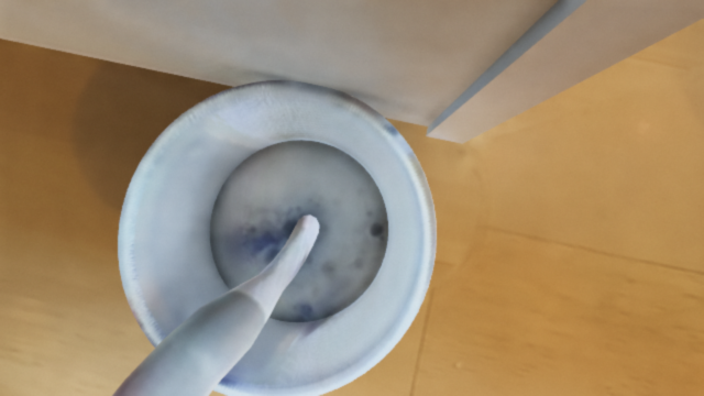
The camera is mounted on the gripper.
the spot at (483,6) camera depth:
3.4 in
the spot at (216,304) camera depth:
6.3 in
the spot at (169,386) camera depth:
5.2 in
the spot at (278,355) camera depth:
7.7 in
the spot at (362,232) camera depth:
9.7 in
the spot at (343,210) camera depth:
9.7 in
